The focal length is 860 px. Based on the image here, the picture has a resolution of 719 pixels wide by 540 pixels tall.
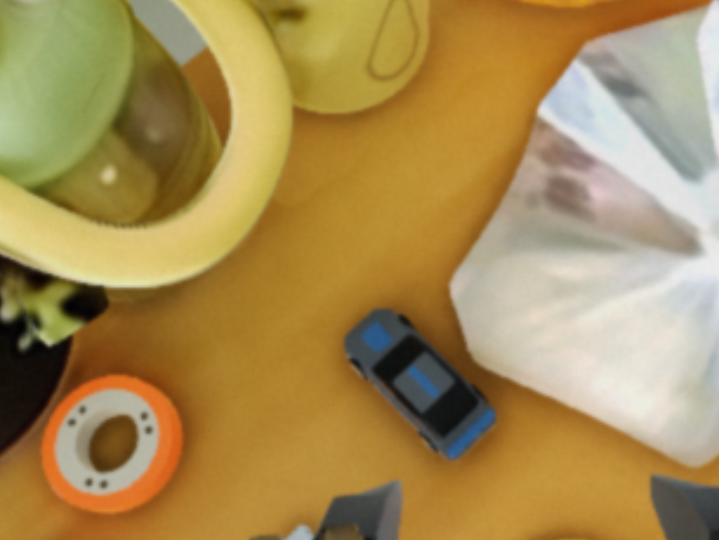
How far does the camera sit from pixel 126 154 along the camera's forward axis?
32.4 cm

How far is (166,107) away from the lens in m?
0.334

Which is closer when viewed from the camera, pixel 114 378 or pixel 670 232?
pixel 670 232

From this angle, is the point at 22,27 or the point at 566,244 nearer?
the point at 22,27

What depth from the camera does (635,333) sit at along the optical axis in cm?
29.5

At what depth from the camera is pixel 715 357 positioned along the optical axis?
0.948 ft

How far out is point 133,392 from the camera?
352 millimetres

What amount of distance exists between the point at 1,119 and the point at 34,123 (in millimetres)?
11

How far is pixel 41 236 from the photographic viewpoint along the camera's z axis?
0.271 meters

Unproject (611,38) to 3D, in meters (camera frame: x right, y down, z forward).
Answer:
(0.113, -0.104, 0.377)

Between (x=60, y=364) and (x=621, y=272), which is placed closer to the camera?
(x=621, y=272)

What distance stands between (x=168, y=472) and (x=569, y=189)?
19.3cm

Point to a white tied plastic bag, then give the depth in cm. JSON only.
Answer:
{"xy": [706, 236], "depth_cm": 28.6}

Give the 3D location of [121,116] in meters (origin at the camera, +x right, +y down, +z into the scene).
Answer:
(-0.086, -0.056, 0.318)

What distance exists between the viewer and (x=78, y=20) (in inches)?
11.05

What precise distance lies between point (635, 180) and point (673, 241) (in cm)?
3.3

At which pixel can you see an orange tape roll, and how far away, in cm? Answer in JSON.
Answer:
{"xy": [109, 489], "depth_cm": 33.8}

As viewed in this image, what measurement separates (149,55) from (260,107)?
0.160 feet

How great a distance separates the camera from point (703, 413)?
29.8 centimetres
